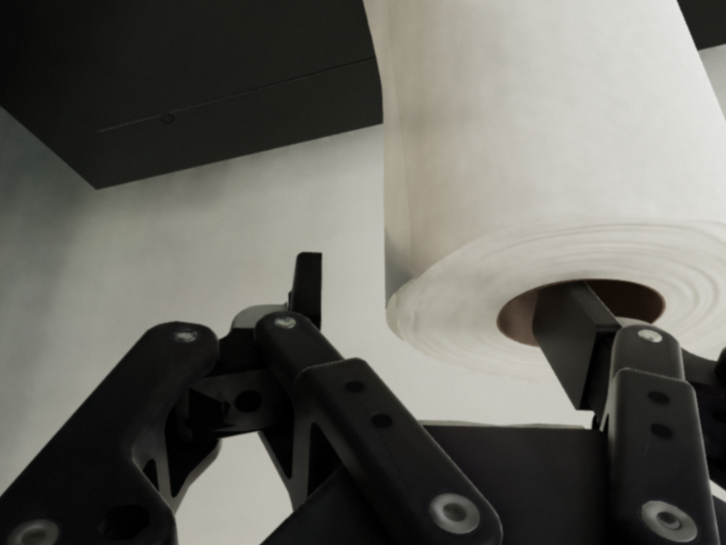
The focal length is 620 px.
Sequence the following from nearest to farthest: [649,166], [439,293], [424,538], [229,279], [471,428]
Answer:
[424,538] → [471,428] → [649,166] → [439,293] → [229,279]

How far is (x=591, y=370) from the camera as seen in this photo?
137 mm

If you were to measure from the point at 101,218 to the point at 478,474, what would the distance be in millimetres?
632

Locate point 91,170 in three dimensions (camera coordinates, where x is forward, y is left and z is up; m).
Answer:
(0.558, 0.247, 0.092)

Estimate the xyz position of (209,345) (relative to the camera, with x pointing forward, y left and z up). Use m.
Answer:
(0.112, 0.028, -0.013)

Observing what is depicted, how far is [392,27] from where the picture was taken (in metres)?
0.206

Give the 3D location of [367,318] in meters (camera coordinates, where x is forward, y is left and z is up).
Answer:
(0.493, -0.003, -0.036)

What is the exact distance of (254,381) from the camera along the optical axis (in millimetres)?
117

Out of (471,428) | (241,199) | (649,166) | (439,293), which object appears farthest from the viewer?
(241,199)

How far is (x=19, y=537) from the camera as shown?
0.229 feet

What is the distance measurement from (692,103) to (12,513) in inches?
6.29

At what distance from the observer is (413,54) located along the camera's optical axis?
0.604 ft

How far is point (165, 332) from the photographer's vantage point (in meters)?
0.114

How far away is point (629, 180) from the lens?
132 mm

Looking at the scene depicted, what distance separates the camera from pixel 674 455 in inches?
3.37

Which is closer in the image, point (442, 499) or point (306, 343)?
point (442, 499)

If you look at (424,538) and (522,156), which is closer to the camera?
(424,538)

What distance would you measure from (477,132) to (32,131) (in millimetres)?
480

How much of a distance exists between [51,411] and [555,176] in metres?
0.541

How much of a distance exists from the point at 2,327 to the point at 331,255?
35.3 cm

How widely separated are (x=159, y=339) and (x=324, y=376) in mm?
35

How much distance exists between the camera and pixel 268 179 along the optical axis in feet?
1.953
